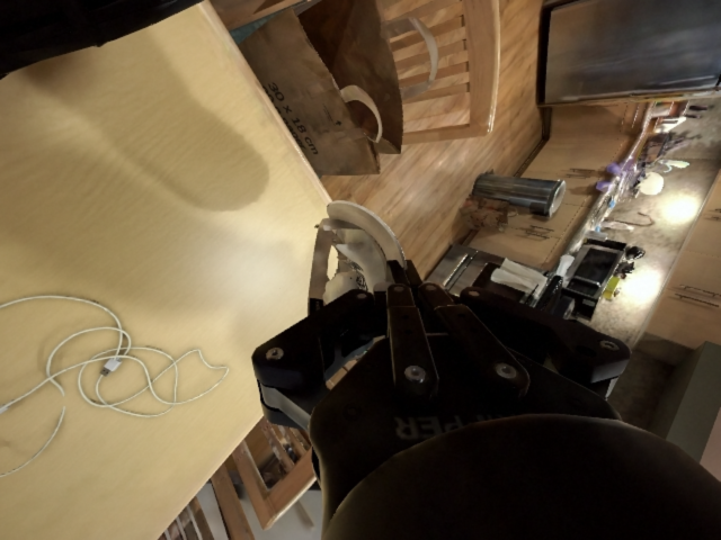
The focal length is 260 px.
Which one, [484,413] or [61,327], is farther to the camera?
[61,327]

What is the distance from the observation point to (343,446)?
0.06m

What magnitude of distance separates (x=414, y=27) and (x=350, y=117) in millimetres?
169

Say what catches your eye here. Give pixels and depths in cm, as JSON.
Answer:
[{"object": "chair", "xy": [481, 66], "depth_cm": 62.7}, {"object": "white charging cable", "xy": [109, 366], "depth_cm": 40.9}]

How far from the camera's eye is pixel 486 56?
1.993 feet

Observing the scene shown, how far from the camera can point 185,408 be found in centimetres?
52.7

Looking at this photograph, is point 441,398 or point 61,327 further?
point 61,327

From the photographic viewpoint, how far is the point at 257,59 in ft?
1.58

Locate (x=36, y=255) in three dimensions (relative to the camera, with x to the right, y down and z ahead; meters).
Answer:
(-0.401, -0.017, 0.328)

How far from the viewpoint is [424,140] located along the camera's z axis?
33.10 inches

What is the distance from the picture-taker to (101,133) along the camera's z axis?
0.33 metres

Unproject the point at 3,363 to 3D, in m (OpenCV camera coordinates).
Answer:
(-0.460, 0.121, 0.342)

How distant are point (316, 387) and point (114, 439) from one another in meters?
0.62

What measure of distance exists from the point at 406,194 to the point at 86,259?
175.2 centimetres

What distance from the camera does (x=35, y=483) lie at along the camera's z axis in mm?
408

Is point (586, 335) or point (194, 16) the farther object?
point (194, 16)

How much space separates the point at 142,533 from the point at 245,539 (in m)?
0.25

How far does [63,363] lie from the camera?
38.1 cm
